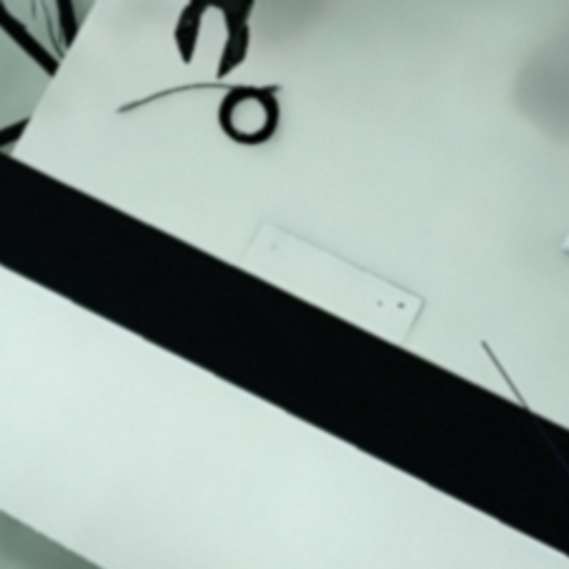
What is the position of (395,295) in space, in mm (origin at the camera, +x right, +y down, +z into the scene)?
(171, 16, 3425)

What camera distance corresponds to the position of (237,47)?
10.974 feet

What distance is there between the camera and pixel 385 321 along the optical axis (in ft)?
11.213

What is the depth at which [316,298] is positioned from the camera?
3.455 meters

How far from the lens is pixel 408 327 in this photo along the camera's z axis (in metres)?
3.407

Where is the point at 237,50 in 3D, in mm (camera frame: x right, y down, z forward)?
(-72, -356, 3348)

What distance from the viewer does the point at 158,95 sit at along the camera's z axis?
142.08 inches

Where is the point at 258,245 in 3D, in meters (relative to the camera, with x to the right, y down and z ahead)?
(-0.041, -0.063, 3.501)

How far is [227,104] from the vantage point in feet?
11.720

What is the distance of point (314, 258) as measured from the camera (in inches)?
136.72

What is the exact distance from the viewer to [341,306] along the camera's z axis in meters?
3.442

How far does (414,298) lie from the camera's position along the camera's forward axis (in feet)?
11.208
